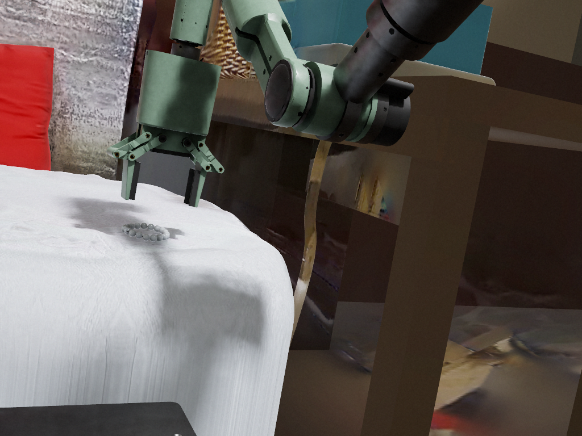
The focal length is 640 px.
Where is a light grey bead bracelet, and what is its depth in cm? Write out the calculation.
Pixel: (162, 231)
Edge pixels: (121, 228), (169, 235)
Apparent size = sqrt((169 - 121)**2 + (235 - 228)**2) = 49 px
True size ~ 6.5 cm
Distance from the camera = focal length * true size / apparent size = 640 * 6.5 / 49 = 84.9 cm
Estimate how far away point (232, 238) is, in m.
0.956
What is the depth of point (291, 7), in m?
1.203
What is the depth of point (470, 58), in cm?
114.4
